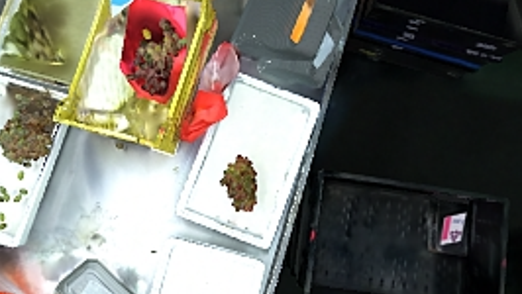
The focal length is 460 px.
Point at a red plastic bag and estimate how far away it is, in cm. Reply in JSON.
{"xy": [205, 114], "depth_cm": 131.8}
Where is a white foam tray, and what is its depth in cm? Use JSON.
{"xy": [260, 130], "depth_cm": 144.3}
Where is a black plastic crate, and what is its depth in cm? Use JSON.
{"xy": [354, 230], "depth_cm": 159.8}
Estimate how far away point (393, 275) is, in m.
1.58
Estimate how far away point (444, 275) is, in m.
1.59
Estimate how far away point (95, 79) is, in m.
1.27
